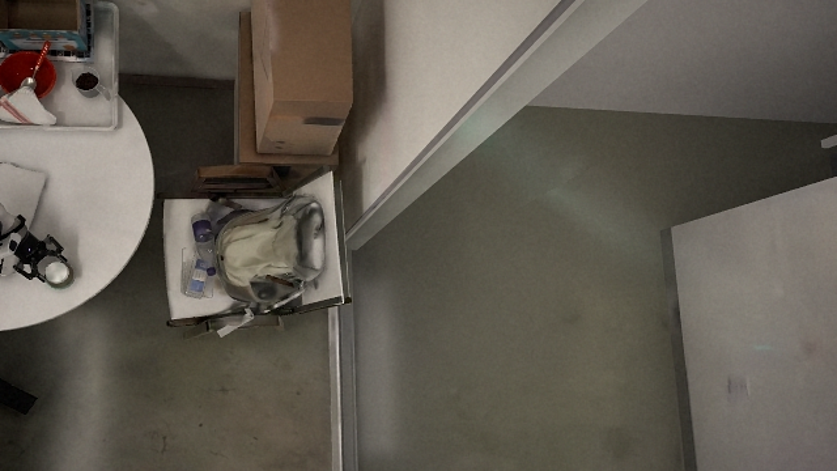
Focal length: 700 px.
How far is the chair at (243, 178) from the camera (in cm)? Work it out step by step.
Real size ≈ 29.4 cm
Endpoints: (192, 178), (279, 178)
Size in the image = 279 - 192 = 87 px
Depth = focal length · real size / size in the image = 700 · 29.4 / 87 = 236.6 cm
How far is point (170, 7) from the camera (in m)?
2.446
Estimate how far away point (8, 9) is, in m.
2.243
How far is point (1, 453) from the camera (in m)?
2.703
